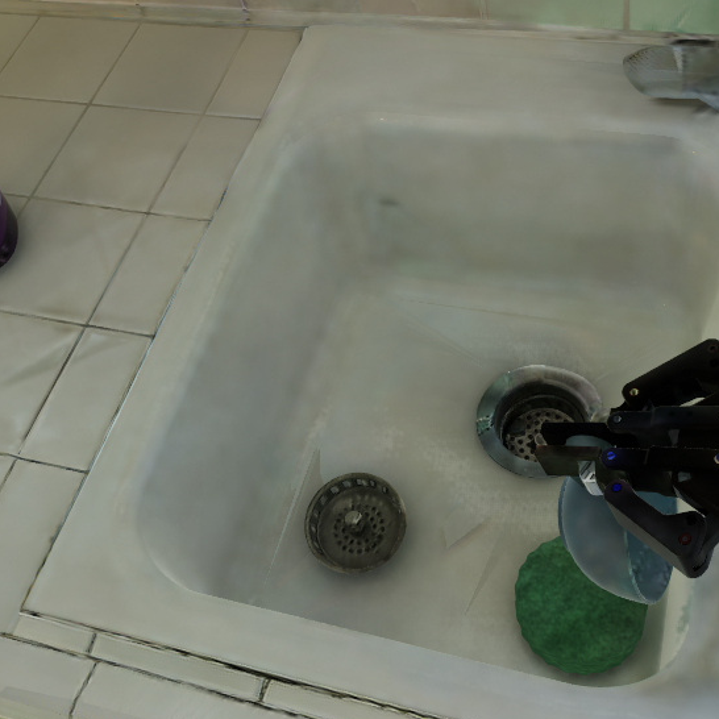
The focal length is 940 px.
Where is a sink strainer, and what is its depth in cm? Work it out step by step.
Pixel: (346, 532)
Opposite edges: (318, 560), (392, 486)
Apparent span = √((392 - 318)² + (560 - 486)²) = 105 px
Real span ≈ 8.3 cm
Distance = focal length × real span / apparent span = 940 × 8.3 / 105 = 74.3 cm
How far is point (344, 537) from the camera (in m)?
0.772
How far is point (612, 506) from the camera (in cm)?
47.7
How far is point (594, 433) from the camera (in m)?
0.510
